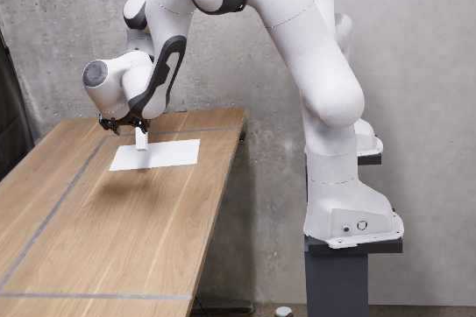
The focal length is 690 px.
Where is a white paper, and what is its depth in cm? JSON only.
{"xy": [151, 159], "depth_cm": 222.2}
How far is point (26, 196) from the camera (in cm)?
208.9
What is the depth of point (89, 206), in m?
1.964
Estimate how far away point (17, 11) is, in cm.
261.9
